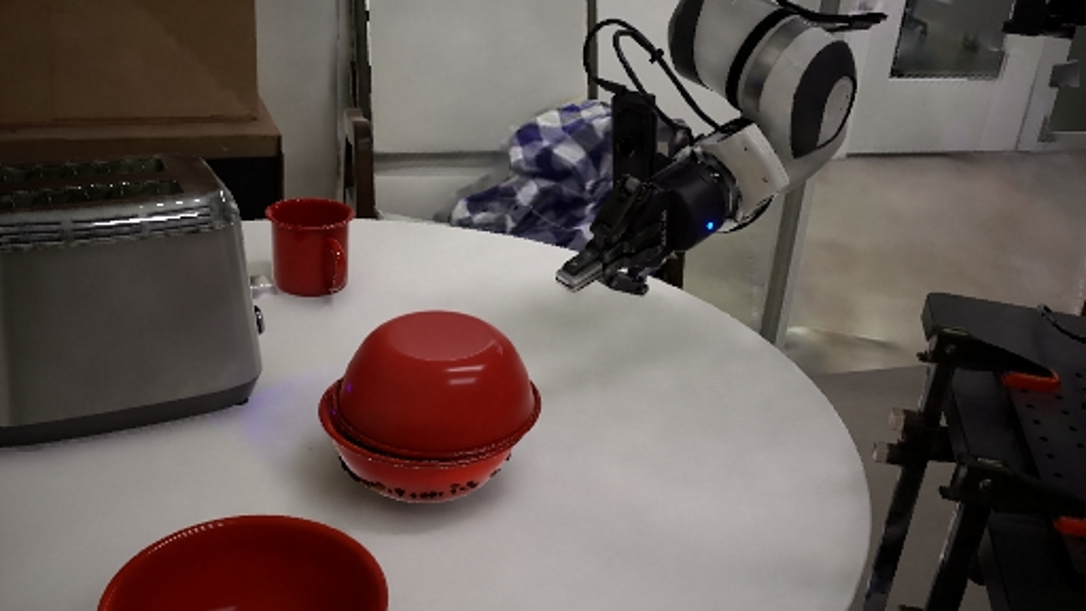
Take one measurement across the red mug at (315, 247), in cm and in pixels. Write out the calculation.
Real span ≈ 8.1 cm
Edge pixels: (271, 247), (349, 247)
Apparent span = 349 - 271 = 78 px
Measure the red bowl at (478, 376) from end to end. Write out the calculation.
Real span ≈ 15.9 cm
Edge pixels: (335, 385), (533, 385)
Apparent span = 533 - 335 = 198 px
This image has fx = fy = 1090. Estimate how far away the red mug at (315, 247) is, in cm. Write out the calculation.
Depth = focal length × real span / apparent span = 1090 × 8.1 / 78 = 113.2 cm
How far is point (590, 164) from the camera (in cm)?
197.6
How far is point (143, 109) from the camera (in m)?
1.596
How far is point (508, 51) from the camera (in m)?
2.022
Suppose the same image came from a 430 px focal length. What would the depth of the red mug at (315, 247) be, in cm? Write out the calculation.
Depth = focal length × real span / apparent span = 430 × 8.1 / 78 = 44.7 cm
